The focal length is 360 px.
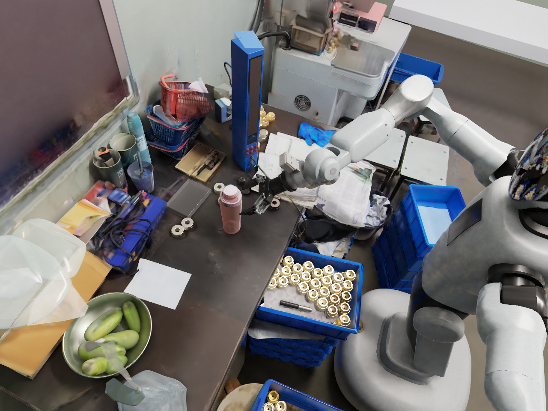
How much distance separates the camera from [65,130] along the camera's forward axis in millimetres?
1044

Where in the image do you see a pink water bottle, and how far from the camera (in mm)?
(231,205), 1108 mm

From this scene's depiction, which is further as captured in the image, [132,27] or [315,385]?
[315,385]

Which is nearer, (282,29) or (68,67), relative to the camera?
(68,67)

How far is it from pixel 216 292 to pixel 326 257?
421 mm

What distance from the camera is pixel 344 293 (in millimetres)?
1277

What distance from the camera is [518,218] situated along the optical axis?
2.569 ft

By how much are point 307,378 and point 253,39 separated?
1.46 m

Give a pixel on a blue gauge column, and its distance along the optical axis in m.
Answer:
(243, 120), 1.231 m

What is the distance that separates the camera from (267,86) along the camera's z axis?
2.76m

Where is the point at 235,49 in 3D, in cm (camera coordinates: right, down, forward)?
(-11.4, -46.1, 107.0)

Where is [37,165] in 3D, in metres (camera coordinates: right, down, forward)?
(-0.653, -0.109, 0.996)

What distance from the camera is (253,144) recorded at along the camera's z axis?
1337mm

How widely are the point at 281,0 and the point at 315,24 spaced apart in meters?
0.28

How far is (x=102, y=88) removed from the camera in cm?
112.1

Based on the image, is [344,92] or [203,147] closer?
[203,147]

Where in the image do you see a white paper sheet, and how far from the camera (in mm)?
(163,288), 1116 mm

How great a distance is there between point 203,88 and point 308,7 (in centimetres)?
105.2

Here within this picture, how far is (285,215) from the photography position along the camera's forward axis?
1320 millimetres

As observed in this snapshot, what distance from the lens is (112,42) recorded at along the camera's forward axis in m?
1.08

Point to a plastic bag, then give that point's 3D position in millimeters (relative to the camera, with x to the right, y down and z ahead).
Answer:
(25, 295), at (-570, 205, 827)
